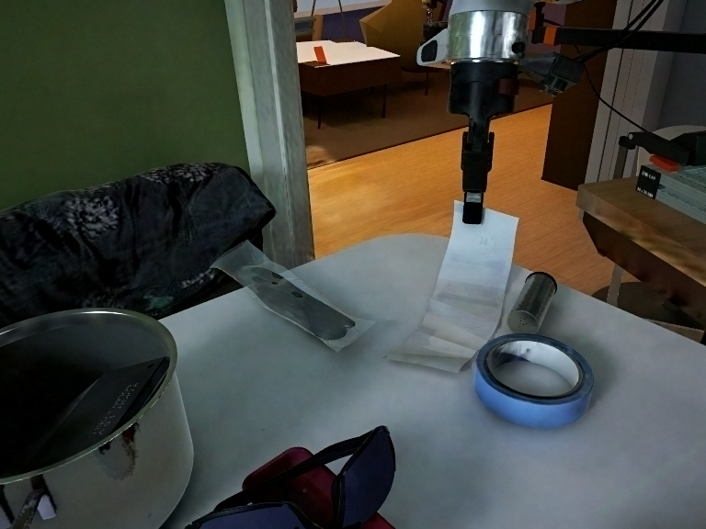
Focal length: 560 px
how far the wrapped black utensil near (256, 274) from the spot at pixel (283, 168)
24.3 inches
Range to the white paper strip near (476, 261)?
26.0 inches
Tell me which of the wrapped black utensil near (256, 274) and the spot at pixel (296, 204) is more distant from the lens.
the spot at pixel (296, 204)
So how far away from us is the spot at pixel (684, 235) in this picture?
27.2 inches
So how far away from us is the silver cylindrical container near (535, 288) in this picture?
22.6 inches
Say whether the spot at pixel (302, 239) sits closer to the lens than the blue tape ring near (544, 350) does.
nope
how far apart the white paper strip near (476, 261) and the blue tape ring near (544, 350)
7.0 inches
